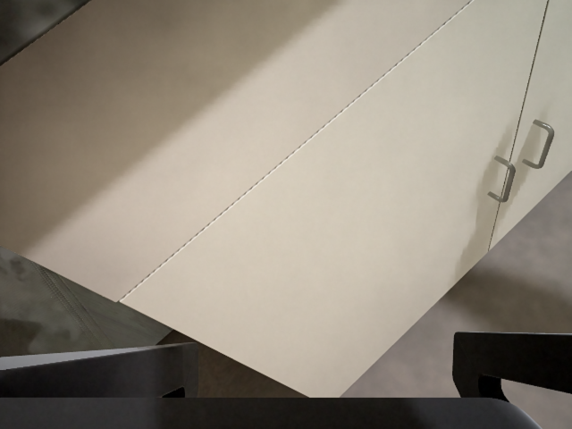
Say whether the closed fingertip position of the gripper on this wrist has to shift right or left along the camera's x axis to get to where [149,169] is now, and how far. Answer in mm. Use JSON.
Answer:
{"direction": "left", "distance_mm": 98}

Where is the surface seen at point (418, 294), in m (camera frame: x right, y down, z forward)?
(0.268, 0.161, 0.786)

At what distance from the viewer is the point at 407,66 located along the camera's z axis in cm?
34.5

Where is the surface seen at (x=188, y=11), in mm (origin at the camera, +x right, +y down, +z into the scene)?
(-52, -108, 207)

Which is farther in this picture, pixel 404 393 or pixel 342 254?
pixel 404 393

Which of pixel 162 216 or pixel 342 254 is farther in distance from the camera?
pixel 342 254

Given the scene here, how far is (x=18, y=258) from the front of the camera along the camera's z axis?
0.777 m

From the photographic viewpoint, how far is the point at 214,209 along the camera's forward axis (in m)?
0.303

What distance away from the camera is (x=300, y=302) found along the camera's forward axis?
48.6 centimetres

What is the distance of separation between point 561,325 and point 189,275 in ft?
3.017

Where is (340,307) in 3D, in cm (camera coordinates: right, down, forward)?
(8.1, 13.6, 57.4)

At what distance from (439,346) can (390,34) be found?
2.735ft

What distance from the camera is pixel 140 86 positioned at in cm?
21.4

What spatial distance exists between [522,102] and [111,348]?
1110 mm

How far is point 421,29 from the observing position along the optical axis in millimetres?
327

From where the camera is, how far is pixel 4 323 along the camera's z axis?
842 mm

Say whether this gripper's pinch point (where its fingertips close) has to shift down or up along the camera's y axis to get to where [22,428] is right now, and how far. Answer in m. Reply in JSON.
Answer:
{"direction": "up", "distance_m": 0.024}

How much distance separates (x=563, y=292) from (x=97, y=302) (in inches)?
43.99

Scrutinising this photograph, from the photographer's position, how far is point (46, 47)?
0.179 m

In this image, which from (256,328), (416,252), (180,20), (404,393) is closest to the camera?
(180,20)

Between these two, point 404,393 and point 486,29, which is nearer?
point 486,29

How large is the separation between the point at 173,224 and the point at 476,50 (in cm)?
34.6

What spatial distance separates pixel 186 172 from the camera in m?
0.266

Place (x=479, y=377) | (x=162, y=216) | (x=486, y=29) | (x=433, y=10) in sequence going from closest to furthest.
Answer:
(x=479, y=377), (x=162, y=216), (x=433, y=10), (x=486, y=29)

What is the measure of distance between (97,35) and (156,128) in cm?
5.9

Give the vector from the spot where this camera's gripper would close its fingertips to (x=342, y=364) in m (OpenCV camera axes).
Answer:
(0.097, 0.245, 0.634)

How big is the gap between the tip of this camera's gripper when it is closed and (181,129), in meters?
0.181
